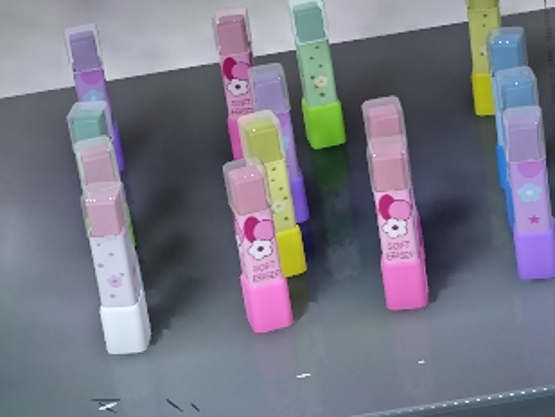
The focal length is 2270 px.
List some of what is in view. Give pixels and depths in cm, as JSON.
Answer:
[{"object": "green stick", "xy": [324, 119], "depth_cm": 112.4}, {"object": "purple stick", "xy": [534, 221], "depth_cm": 96.9}]

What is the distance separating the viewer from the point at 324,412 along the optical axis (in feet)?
2.985

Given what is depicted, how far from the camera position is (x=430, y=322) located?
96.2cm

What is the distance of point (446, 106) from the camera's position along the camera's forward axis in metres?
1.154

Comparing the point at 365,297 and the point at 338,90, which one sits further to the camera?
the point at 338,90

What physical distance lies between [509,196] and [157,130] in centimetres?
23.7

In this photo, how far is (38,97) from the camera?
124.1cm

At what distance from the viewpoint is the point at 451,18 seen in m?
1.269

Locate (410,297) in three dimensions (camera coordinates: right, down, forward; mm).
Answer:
(57, 38, 971)

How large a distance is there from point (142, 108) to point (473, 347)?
32.8 cm

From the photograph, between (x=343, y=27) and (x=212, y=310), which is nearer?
(x=212, y=310)

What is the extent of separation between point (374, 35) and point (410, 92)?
10.3 cm

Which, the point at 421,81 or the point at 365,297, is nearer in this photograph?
the point at 365,297

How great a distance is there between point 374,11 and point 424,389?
39.5cm

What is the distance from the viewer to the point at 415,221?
0.968 meters

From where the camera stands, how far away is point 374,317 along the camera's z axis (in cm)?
97.3

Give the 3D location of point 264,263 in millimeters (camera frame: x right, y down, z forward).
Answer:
(-5, 23, 961)

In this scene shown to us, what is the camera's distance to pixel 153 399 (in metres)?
0.937
